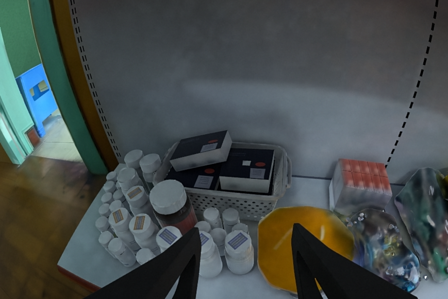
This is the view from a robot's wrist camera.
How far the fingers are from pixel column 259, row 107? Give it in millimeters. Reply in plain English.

The separation between the fingertips and pixel column 259, row 107 measures 332 millimetres.

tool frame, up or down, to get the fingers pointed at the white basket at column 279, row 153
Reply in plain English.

To aim directly at the white basket at column 279, row 153, the end effector must shift, in its own frame, down.

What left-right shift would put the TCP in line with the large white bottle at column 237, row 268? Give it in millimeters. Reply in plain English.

The horizontal offset in the image from the tool tip to the large white bottle at column 237, row 268 is 16 millimetres to the left.

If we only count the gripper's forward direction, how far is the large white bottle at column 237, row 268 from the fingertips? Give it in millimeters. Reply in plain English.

Only counting the approach direction, the large white bottle at column 237, row 268 is forward of the fingertip plane by 133 millimetres.

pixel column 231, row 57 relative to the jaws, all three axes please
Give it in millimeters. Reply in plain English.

Expressed in the hand's own frame, the displacement to pixel column 231, row 57 is 26 millimetres to the left, 101 millimetres up and 311 millimetres forward.

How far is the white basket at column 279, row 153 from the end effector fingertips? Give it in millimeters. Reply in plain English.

Distance from the fingertips to the white basket at column 279, row 153: 352 millimetres.

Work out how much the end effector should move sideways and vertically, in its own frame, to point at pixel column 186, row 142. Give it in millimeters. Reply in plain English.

The alignment correction needed for pixel column 186, row 142 in the end effector's frame is 123 millimetres to the left and 62 millimetres down.

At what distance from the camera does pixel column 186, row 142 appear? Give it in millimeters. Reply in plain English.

The distance between the lens and pixel column 186, row 142 is 433 millimetres.

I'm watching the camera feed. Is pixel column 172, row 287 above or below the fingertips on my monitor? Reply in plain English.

In the picture, pixel column 172, row 287 is below the fingertips.

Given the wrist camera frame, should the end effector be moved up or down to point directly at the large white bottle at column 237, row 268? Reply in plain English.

In the gripper's camera frame, the direction toward the large white bottle at column 237, row 268 is down.

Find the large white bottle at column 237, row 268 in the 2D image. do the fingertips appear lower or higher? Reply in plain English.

The fingertips are higher in the 2D image.

